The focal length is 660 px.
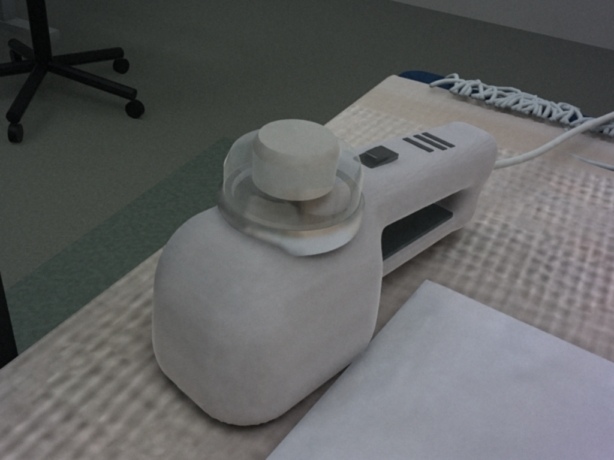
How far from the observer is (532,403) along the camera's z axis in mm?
294

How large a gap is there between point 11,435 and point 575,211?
365 mm

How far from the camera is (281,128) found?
0.861ft

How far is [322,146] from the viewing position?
25.4 cm

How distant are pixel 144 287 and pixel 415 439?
15.9 centimetres

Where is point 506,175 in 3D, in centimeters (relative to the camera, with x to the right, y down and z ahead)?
(14.6, -4.0, 48.3)

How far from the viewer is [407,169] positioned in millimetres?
308

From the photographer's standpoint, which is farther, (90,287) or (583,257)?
(90,287)

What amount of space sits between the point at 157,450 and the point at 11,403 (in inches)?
2.62

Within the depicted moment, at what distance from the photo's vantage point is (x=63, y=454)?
0.850 ft

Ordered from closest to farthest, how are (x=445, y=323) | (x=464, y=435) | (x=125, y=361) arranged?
(x=464, y=435)
(x=125, y=361)
(x=445, y=323)

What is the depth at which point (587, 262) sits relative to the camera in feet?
1.319

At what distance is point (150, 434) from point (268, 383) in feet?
0.181

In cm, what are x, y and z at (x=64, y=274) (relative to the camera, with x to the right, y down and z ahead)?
(-52.9, 9.6, 144.2)

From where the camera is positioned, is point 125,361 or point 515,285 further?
point 515,285

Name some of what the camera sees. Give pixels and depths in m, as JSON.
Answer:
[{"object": "white power cord", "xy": [528, 157], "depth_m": 0.446}, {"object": "white handheld steamer", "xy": [229, 332], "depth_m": 0.247}]

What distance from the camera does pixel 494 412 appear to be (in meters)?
0.288

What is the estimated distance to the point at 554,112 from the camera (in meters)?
0.564
